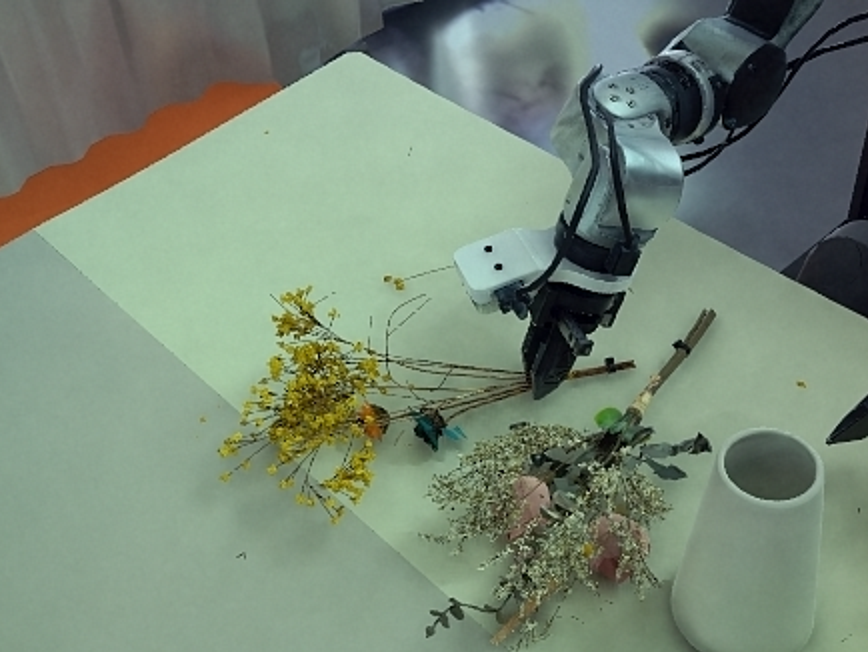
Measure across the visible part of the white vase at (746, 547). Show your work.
Actual size ≈ 7.2 cm
Edges: (686, 542), (819, 554)
Apparent size = √((819 − 686)² + (554 − 542)²) = 134 px
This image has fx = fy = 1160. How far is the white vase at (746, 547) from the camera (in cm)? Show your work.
Depth = focal length × actual size ÷ apparent size = 1160 × 7.2 ÷ 134 = 62.3 cm
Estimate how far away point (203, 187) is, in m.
1.08
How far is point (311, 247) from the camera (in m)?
1.00
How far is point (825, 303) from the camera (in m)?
0.88
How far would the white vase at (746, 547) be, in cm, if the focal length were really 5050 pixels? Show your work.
Depth = focal length × actual size ÷ apparent size = 5050 × 7.2 ÷ 134 = 271.3 cm
